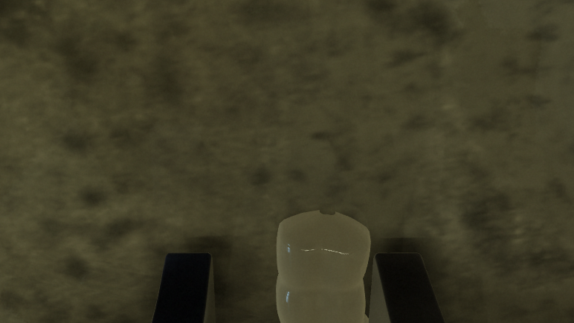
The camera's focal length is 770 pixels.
At what distance from the camera does pixel (456,168) appear? Report lengths in cm. Digits only. -> 12.4
How far does pixel (417,290) lie from the point of view of this shot? Report lengths in cm. Digits only. -> 11.0
Please report the distance between the lens and pixel (510,304). Report lengths in cm. Digits only. -> 13.5
